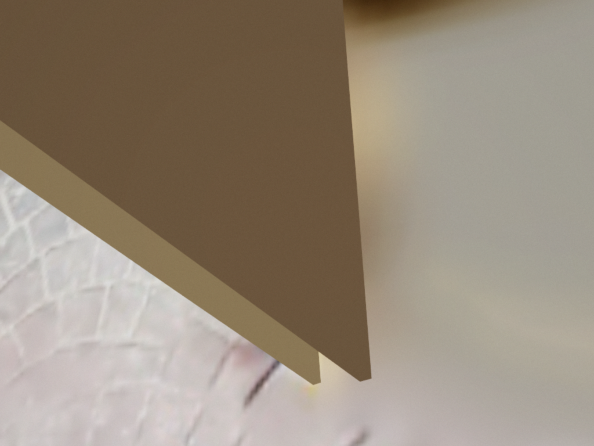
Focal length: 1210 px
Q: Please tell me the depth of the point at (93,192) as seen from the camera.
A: From where the picture was taken, the point at (93,192) is about 6.4 ft away.
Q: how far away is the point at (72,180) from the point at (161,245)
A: The real-world distance between the point at (161,245) and the point at (72,180) is approximately 0.7 ft.
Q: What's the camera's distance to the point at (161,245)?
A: From the viewpoint of this photo, the point at (161,245) is 6.8 ft away.
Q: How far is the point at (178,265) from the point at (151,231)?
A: Going straight from the point at (178,265) to the point at (151,231) covers 0.3 ft.
